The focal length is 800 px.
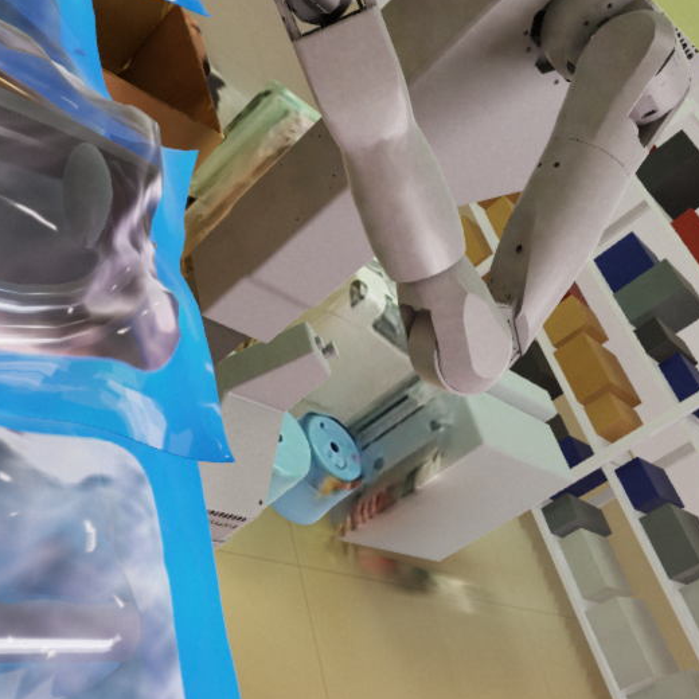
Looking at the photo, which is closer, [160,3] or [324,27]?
[324,27]

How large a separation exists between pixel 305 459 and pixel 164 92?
1.062 m

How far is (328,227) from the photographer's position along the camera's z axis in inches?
50.25

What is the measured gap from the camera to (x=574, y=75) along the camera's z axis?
1011mm

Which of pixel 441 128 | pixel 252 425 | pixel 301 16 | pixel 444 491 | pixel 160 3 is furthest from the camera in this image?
pixel 444 491

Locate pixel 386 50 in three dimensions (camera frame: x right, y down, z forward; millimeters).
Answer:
(36, -291, 782)

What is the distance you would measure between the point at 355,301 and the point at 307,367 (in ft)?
1.755

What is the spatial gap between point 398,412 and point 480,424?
0.284m

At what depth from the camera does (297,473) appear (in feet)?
6.852

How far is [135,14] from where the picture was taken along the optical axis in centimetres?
149.7

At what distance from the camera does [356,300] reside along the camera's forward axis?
212.6cm

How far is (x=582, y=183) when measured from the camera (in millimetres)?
952

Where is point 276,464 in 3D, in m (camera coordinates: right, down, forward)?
(-0.188, 0.295, 2.043)

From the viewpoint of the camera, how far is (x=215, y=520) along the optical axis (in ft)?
5.319

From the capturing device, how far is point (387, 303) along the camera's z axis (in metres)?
2.169

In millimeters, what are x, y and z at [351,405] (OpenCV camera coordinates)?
(6, 178, 2529)

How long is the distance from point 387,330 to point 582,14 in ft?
4.298

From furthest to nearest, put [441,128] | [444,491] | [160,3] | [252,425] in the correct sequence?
[444,491], [252,425], [160,3], [441,128]

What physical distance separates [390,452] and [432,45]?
1.492 meters

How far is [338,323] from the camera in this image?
218.9 centimetres

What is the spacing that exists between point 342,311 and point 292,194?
851mm

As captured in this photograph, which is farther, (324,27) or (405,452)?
(405,452)

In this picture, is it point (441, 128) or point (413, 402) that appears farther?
point (413, 402)
